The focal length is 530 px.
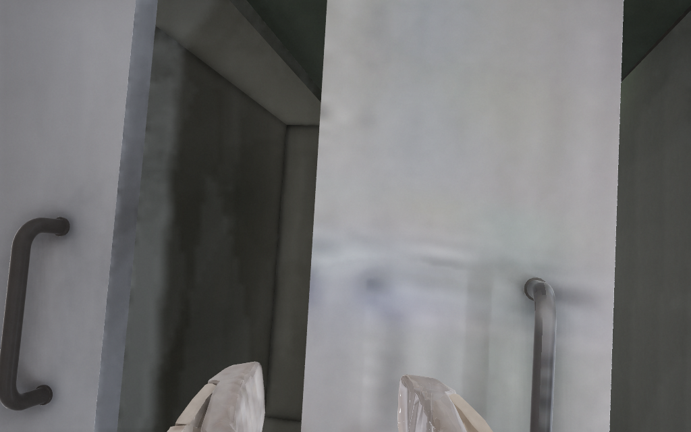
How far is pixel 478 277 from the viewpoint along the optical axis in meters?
0.240

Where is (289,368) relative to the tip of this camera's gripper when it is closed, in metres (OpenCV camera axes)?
(-0.088, 0.185, 0.690)

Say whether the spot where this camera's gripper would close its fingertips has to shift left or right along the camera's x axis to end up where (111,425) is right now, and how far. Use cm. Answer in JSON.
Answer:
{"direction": "left", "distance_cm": 12.1}

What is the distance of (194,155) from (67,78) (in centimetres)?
30.6

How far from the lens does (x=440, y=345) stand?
0.792 ft

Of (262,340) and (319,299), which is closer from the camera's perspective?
(319,299)

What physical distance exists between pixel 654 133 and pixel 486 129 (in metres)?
0.362

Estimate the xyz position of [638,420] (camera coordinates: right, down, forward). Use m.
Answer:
(0.285, 0.199, 0.519)

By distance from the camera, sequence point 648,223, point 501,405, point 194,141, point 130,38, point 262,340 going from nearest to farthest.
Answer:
point 501,405, point 130,38, point 648,223, point 194,141, point 262,340

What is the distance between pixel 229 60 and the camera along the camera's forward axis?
1.962ft

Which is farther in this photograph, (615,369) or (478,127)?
(615,369)

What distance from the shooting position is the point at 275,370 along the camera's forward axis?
879mm

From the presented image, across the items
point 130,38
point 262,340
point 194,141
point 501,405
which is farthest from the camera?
point 262,340

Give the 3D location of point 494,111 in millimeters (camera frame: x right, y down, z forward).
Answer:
(68, -48, 245)

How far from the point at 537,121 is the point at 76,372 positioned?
0.857ft

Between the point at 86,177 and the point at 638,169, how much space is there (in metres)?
0.524

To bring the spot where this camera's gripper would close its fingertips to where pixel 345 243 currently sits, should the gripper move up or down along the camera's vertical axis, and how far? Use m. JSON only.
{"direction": "up", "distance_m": 0.052}

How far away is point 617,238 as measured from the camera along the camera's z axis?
0.619 metres

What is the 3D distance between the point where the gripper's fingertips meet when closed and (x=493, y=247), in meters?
0.104

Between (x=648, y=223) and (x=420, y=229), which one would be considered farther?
(x=648, y=223)

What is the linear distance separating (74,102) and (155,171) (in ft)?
0.780

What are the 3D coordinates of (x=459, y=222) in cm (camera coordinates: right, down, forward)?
(5.2, 0.3, 24.4)

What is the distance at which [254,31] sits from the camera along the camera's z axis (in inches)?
20.08

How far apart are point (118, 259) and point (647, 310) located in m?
0.474

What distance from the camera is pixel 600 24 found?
9.37 inches

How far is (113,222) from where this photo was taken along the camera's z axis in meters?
0.280

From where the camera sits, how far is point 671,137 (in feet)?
1.558
